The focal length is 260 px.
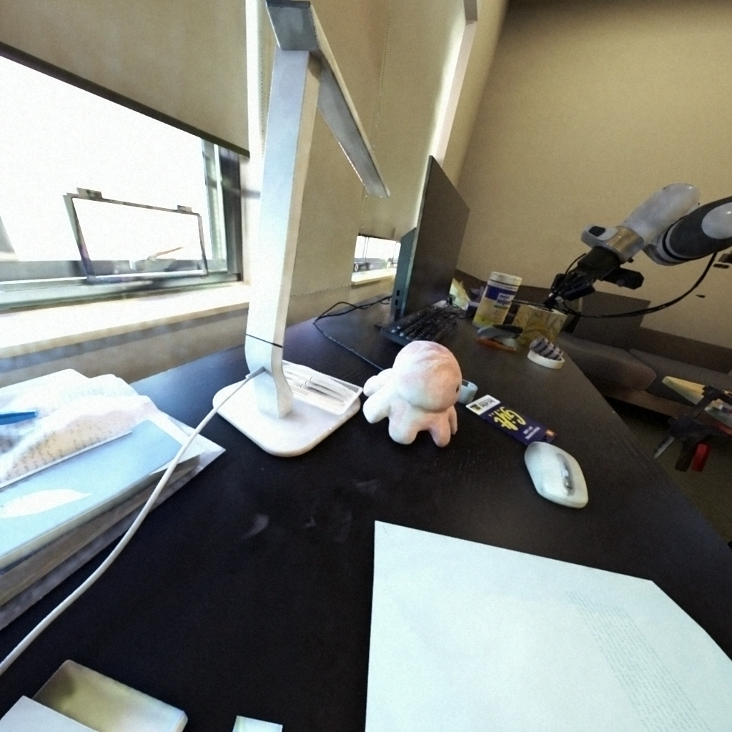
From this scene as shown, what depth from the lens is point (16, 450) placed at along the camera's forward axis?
8.09 inches

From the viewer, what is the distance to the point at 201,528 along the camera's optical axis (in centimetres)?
23.0

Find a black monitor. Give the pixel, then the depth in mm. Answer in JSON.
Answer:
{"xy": [442, 206], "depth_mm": 626}

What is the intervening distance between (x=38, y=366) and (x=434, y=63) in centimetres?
207.8

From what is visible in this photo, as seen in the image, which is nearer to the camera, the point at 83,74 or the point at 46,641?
the point at 46,641

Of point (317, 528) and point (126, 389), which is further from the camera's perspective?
point (126, 389)

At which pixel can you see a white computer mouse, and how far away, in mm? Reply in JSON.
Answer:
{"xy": [567, 487], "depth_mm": 322}

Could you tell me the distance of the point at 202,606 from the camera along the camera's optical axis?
0.19m

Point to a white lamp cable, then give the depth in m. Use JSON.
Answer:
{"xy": [138, 522], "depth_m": 0.176}

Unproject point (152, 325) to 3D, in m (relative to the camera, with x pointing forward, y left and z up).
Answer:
(0.480, 0.397, 0.075)

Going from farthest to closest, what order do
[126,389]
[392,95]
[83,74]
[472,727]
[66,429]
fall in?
[392,95] > [83,74] > [126,389] > [66,429] > [472,727]

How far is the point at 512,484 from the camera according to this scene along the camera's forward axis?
0.34 meters

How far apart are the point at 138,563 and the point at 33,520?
0.07 metres

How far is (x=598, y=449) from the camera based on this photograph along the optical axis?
44.5 cm

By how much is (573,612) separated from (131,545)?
36.1 cm

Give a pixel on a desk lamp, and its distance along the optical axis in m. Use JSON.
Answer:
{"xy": [297, 64], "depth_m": 0.240}

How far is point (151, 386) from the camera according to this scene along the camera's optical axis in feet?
1.26

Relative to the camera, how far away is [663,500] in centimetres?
36.4

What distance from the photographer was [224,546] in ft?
0.72

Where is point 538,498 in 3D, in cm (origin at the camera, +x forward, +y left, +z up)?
(32.7, -21.8, -16.8)

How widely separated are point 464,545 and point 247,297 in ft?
2.30
